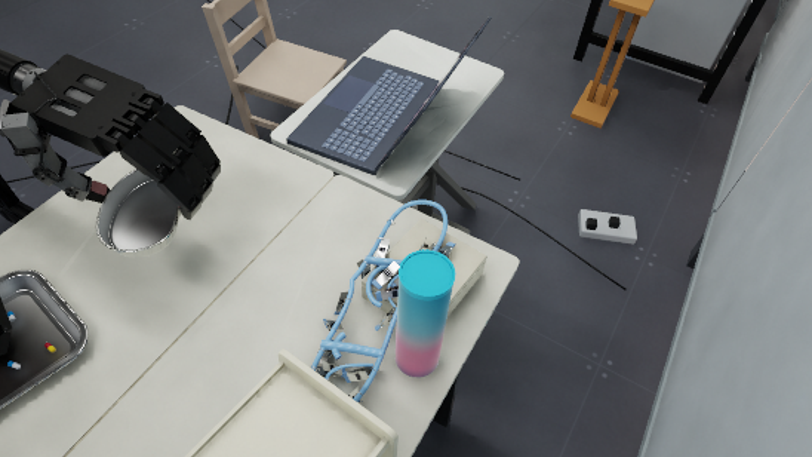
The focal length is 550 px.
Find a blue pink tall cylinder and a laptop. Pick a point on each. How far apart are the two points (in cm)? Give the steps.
Blue pink tall cylinder: pixel (426, 334), depth ≈ 73.1 cm
Laptop: pixel (347, 117), depth ≈ 125.1 cm
Offset in the image plane ≈ 45.7 cm
Depth offset = 125.1 - 73.1 = 52.0 cm
Straight-line distance = √(offset in the image plane² + depth offset²) = √(45.7² + 52.0²) = 69.2 cm
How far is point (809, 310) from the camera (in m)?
0.81
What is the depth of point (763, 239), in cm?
118.8
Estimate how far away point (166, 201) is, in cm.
84.1
